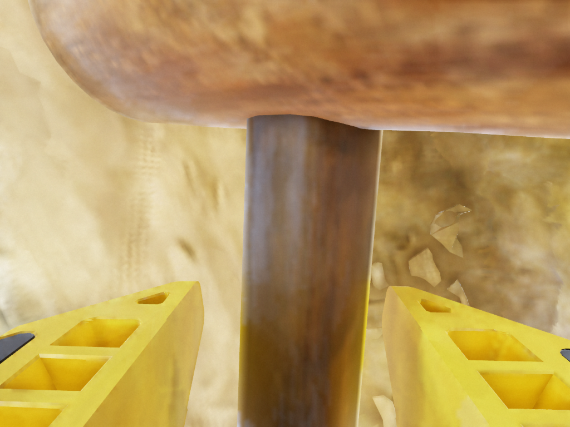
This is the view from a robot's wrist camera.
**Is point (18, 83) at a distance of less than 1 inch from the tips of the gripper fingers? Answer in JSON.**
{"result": false}

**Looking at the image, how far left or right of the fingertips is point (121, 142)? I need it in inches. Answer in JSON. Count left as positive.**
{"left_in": 1.9}

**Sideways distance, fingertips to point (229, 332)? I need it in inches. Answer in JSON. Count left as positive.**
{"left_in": 0.8}

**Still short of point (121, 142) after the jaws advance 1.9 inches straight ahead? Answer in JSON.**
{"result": false}

